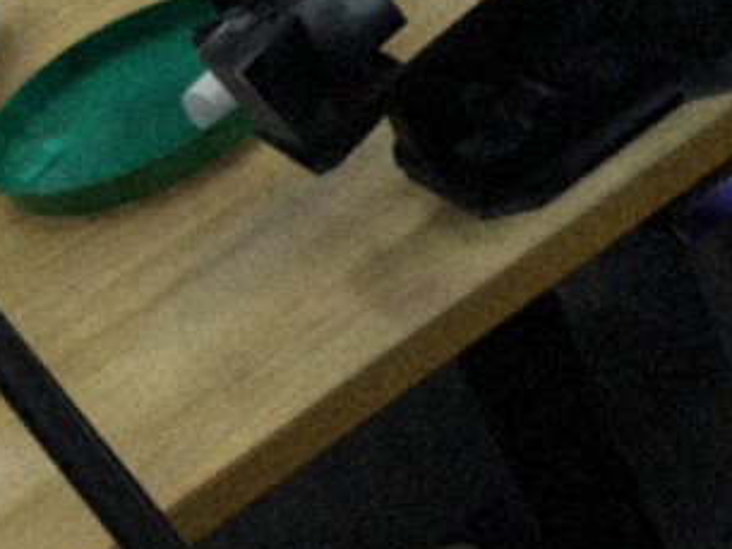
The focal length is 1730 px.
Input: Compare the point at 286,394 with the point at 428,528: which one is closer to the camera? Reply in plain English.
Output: The nearer to the camera, of the point at 286,394 and the point at 428,528, is the point at 286,394.
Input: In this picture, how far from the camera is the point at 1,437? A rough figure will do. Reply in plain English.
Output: The point at 1,437 appears at a camera distance of 29 inches.
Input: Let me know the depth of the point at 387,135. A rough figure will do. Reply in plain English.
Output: The point at 387,135 appears at a camera distance of 32 inches.
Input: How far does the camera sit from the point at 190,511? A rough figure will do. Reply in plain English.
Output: The distance between the lens and the point at 190,511 is 26 inches.
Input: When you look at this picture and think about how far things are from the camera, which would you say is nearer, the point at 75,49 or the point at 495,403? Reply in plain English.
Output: Weighing the point at 75,49 against the point at 495,403 for camera distance, the nearer is the point at 75,49.
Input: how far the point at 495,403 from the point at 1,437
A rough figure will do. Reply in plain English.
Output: As the crow flies, the point at 495,403 to the point at 1,437 is 21 inches.
